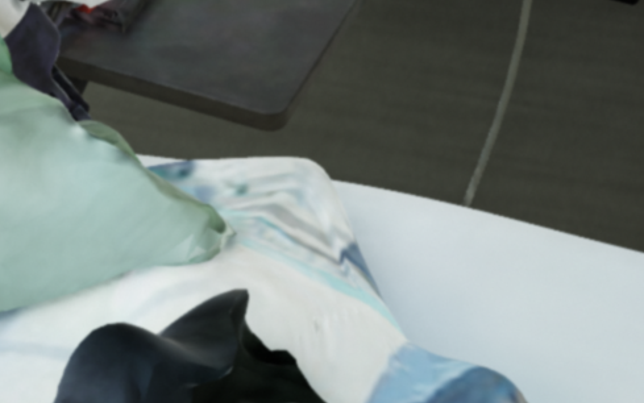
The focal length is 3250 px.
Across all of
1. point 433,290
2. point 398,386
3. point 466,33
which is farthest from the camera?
point 466,33

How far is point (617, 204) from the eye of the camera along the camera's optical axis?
3.460 meters

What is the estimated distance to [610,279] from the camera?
6.148ft

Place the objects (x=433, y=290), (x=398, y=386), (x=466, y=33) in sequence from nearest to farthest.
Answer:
1. (x=398, y=386)
2. (x=433, y=290)
3. (x=466, y=33)

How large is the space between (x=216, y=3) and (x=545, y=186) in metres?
0.941

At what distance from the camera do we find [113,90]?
3.584 metres

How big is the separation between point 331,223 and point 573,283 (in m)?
0.144

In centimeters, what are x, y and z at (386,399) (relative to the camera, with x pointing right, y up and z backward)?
(3.4, -10.4, -171.2)

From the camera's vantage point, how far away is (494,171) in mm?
3495

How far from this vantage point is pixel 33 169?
70.95 inches

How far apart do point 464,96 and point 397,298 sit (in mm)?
1742

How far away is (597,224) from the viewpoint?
11.278 ft

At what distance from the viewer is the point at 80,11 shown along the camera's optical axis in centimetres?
258.2

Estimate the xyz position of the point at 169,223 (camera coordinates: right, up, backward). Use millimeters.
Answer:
(-84, -12, -1787)

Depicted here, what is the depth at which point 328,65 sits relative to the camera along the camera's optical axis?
11.868 ft

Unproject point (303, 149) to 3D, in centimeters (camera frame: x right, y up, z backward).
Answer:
(-2.0, 5.6, -351.8)

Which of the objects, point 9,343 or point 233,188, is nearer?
point 9,343

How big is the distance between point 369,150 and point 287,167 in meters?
1.625

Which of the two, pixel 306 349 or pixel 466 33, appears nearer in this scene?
pixel 306 349

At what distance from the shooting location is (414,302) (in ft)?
6.069

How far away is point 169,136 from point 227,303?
74.08 inches

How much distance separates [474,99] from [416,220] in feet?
5.516

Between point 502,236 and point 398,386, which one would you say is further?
point 502,236
